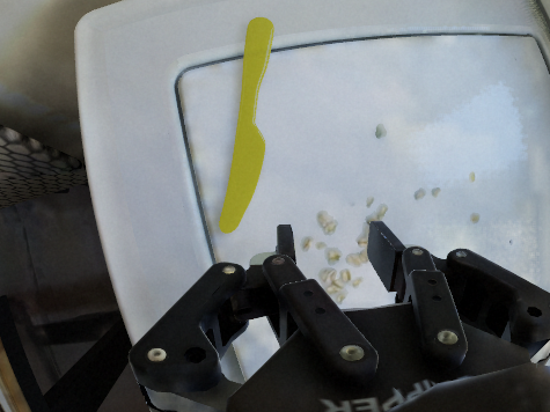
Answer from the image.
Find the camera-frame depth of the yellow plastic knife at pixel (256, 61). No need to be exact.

approximately 23 centimetres

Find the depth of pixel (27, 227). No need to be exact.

approximately 104 centimetres

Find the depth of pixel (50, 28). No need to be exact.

approximately 28 centimetres

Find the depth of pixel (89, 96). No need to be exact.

approximately 22 centimetres

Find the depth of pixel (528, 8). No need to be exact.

approximately 27 centimetres

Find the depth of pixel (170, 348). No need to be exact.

approximately 8 centimetres

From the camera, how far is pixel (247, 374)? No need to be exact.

approximately 23 centimetres

